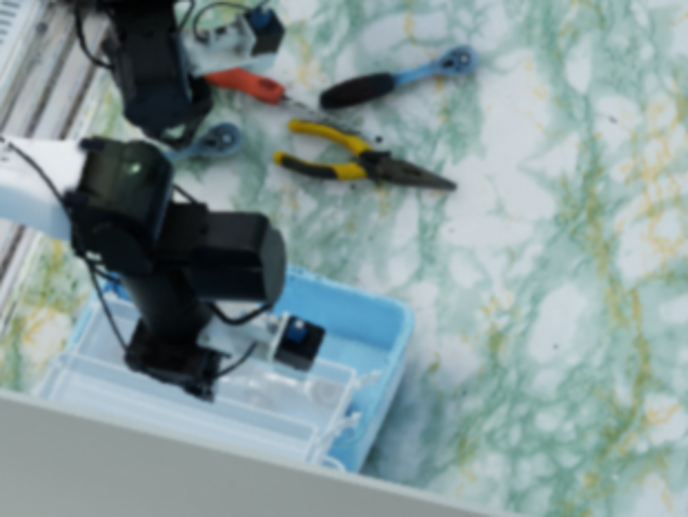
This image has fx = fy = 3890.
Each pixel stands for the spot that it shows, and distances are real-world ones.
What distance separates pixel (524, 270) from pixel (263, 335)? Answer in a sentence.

I'd say 0.44 metres.

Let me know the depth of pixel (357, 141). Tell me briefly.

3.46 metres from the camera.

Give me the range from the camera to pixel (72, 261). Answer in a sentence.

It's roughly 3.41 metres from the lens.

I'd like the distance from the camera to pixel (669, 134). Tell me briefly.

3.47 metres, roughly.

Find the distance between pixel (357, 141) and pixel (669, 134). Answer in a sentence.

I get 0.28 metres.

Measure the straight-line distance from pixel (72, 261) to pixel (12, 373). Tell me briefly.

approx 0.13 metres

